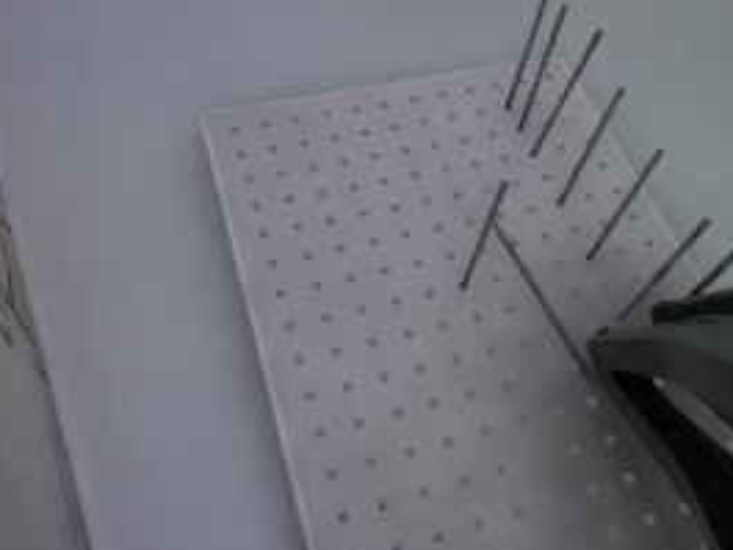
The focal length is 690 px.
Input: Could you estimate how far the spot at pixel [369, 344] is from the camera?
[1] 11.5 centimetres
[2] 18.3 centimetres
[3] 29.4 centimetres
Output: [2]
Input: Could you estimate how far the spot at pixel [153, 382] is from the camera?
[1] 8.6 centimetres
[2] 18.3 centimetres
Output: [2]
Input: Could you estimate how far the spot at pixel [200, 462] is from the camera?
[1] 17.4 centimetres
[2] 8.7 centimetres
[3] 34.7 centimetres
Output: [1]
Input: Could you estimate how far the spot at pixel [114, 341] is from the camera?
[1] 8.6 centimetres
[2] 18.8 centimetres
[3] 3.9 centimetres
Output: [2]
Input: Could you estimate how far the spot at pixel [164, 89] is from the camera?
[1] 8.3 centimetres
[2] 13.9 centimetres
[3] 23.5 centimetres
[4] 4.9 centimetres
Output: [3]
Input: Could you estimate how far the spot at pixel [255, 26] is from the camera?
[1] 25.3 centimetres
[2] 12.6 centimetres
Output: [1]
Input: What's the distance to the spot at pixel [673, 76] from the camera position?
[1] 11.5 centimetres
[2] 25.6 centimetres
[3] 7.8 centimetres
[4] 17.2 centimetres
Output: [2]
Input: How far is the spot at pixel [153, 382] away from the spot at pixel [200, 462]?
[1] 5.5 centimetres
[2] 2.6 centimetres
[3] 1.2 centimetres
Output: [2]
